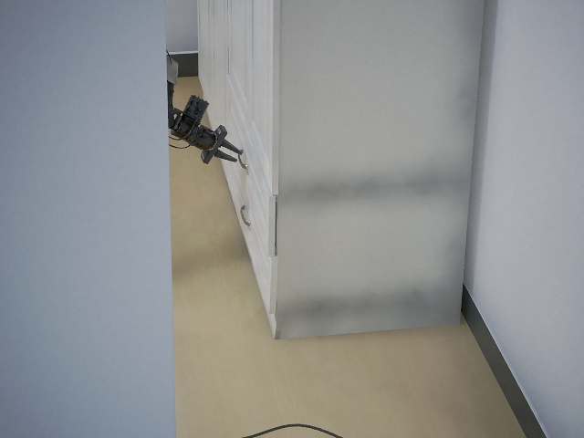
(1) Please report the distance between the lens and the cabinet drawer @ (259,205). Report lengths in m.
Solution: 4.13
(2) I'd like the distance from the camera to the spot at (344,305). Report lengths in m.
Solution: 4.12
(3) What's farther from the viewpoint: the spot at (557,88) or the spot at (370,341)?
Solution: spot at (370,341)
